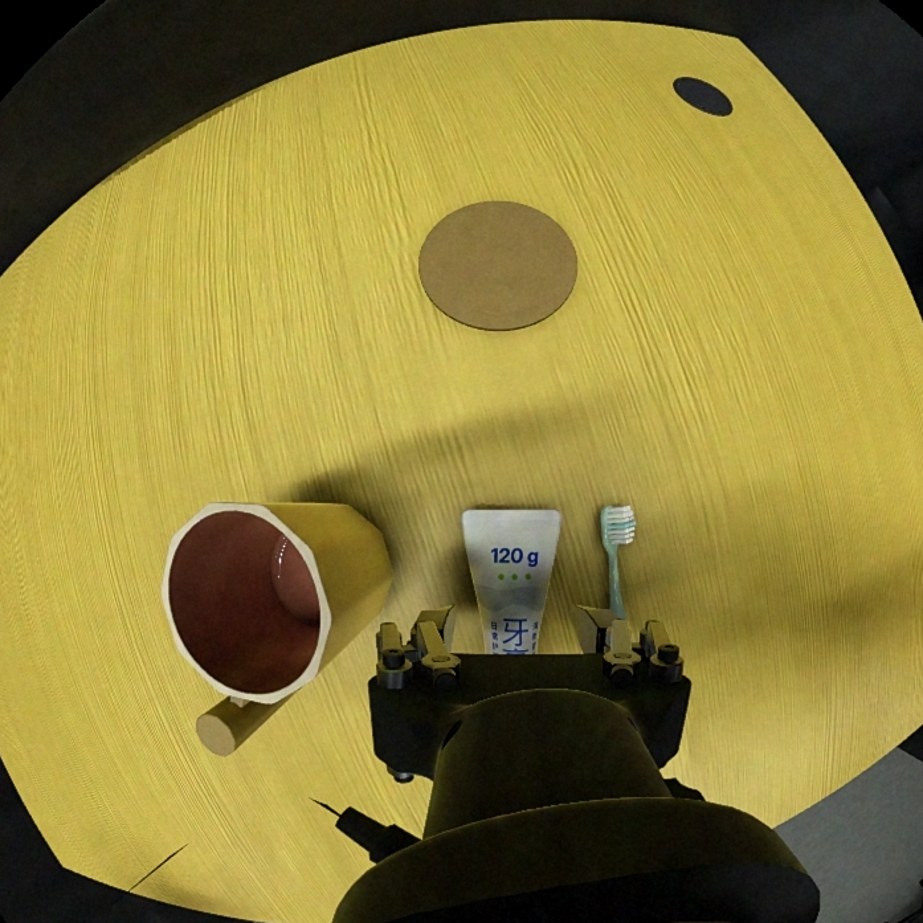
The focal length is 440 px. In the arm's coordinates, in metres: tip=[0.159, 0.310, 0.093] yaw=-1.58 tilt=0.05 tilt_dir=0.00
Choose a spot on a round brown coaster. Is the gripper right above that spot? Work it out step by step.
Round brown coaster: at (489, 265)
Spot straight below the gripper: (512, 603)
Error right in the picture ≈ -0.013 m
Error up in the picture ≈ 0.206 m
Picture right, in the arm's axes = (cos(yaw), sin(yaw)) = (cos(-1.58), sin(-1.58)) = (-0.009, -1.000)
Picture up, in the arm's axes = (-sin(yaw), cos(yaw)) = (1.000, -0.009)
Move = error right × picture right + error up × picture up = -0.013 × (-0.009, -1.000) + 0.206 × (1.000, -0.009) = (0.206, 0.011) m
Goal = tip + move = (0.159, 0.310) + (0.206, 0.011) = (0.365, 0.321) m
Length of the move = √(0.206² + 0.011²) = 0.206 m
Lined up (within 0.02 m)? 0.206 ≥ 0.02, so no
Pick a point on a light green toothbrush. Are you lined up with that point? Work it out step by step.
Light green toothbrush: at (617, 525)
Spot straight below the gripper: (512, 603)
Error right in the picture ≈ 0.058 m
Error up in the picture ≈ 0.046 m
Picture right, in the arm's axes = (cos(yaw), sin(yaw)) = (cos(-1.58), sin(-1.58)) = (-0.009, -1.000)
Picture up, in the arm's axes = (-sin(yaw), cos(yaw)) = (1.000, -0.009)
Move = error right × picture right + error up × picture up = 0.058 × (-0.009, -1.000) + 0.046 × (1.000, -0.009) = (0.045, -0.058) m
Goal = tip + move = (0.159, 0.310) + (0.045, -0.058) = (0.204, 0.252) m
Length of the move = √(0.045² + (-0.058)²) = 0.073 m
Lined up (within 0.02 m)? 0.073 ≥ 0.02, so no
